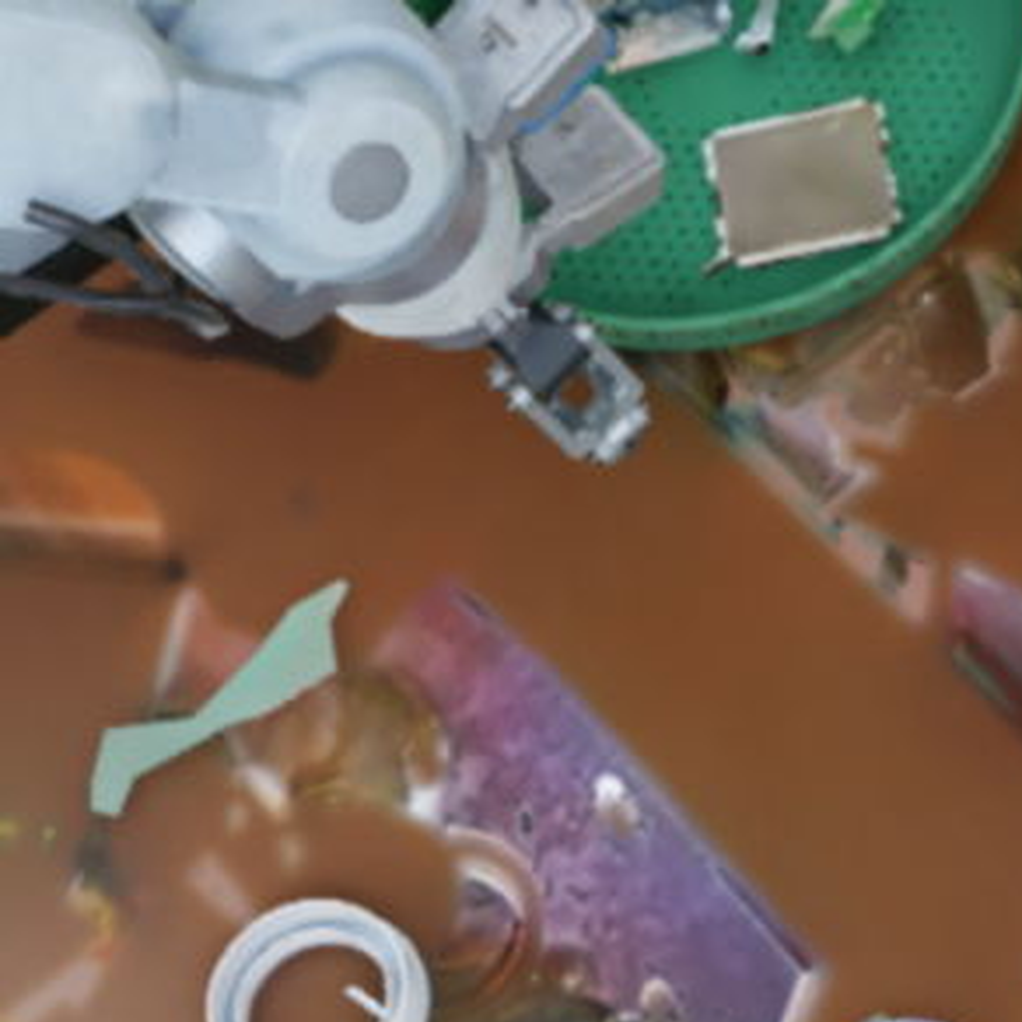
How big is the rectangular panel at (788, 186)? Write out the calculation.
Actual size ≈ 7.0 cm
Edges: (717, 202), (888, 165)
Size in the image = √((888 − 717)² + (202 − 165)²) = 175 px
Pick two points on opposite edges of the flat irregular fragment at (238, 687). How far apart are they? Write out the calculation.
Actual size ≈ 11.0 cm
Edges: (91, 787), (330, 626)
Size in the image = √((330 − 91)² + (787 − 626)²) = 288 px
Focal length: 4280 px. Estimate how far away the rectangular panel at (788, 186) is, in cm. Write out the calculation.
Depth = focal length × actual size ÷ size in the image = 4280 × 7.0 ÷ 175 = 171.2 cm
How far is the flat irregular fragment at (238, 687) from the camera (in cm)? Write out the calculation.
Depth = focal length × actual size ÷ size in the image = 4280 × 11.0 ÷ 288 = 163.5 cm
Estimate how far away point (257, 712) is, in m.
1.655
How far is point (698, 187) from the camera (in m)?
1.730
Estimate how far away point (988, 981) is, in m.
1.549
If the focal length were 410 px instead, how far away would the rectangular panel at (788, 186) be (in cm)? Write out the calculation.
Depth = focal length × actual size ÷ size in the image = 410 × 7.0 ÷ 175 = 16.4 cm
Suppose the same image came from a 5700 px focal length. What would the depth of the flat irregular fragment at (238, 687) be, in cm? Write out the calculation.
Depth = focal length × actual size ÷ size in the image = 5700 × 11.0 ÷ 288 = 217.7 cm
